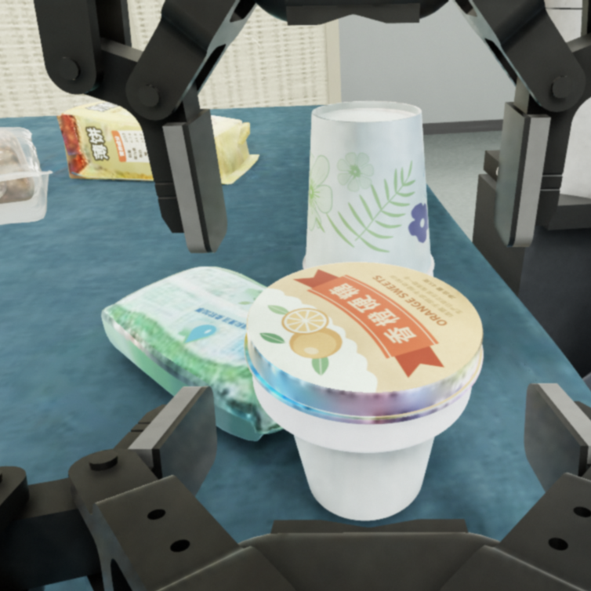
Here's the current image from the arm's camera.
How far ahead, along the approach direction, is the spot at pixel x=535, y=485 from the gripper fingers? Measure in centimeters. Return JSON.
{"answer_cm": 4.5}
gripper cam: up or down to line up with the spot at pixel x=555, y=186? Return JSON.
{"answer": "up"}
Please report the distance between the lens and the spot at pixel x=555, y=186. Measure in centimeters. Return JSON.
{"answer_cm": 14.9}
